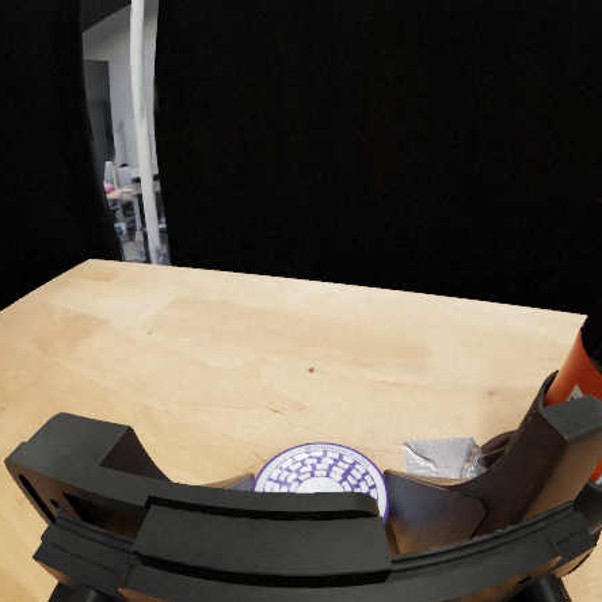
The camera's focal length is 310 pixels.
Operator: Depth reading at the spot at (x=521, y=206)?
[A] 0.27 meters
[B] 0.47 meters
[C] 0.15 meters
Robot: B
Operator: How far does the spot at (x=308, y=96) lie from the point of view of this shot?
[A] 0.46 meters
[B] 0.32 meters
[C] 0.22 meters
[D] 0.15 meters
Robot: A
Operator: Find out if the spot at (x=528, y=235) is farther than 0.8 meters from the camera
[A] Yes
[B] No
Robot: B
Operator: The spot at (x=452, y=528) or the spot at (x=170, y=445), which one's closer?
[A] the spot at (x=170, y=445)
[B] the spot at (x=452, y=528)
Robot: B
Operator: Give me the depth of the spot at (x=178, y=206).
[A] 1.16 meters
[B] 0.64 meters
Robot: B
Operator: Could you tell me how far apart the spot at (x=308, y=96) and the spot at (x=521, y=206) really are?
[A] 0.44 meters
[B] 1.47 meters
[C] 0.81 meters
[D] 2.67 meters
Robot: A
Operator: How far back from the lens is the spot at (x=559, y=400)?
[A] 0.09 meters
[B] 0.05 meters
Robot: A
Operator: Between the spot at (x=559, y=400) and the spot at (x=528, y=235), what's the distance?
[A] 0.55 meters
[B] 0.39 meters
Robot: A
